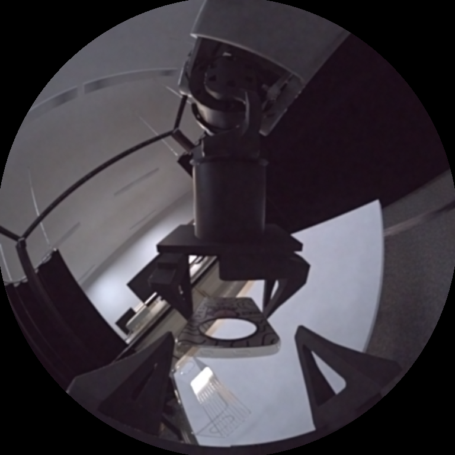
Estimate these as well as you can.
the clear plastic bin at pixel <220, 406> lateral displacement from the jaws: 22 mm left
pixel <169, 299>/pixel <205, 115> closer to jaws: pixel <169, 299>
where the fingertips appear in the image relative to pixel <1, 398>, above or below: above
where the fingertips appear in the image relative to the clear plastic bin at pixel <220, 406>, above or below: above
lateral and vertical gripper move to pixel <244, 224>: 6 mm right / 75 mm up
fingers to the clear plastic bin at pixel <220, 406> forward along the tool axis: 31 mm
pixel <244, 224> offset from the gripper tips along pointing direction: 28 mm
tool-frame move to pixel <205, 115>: 24 mm left / 162 mm up / 48 mm forward
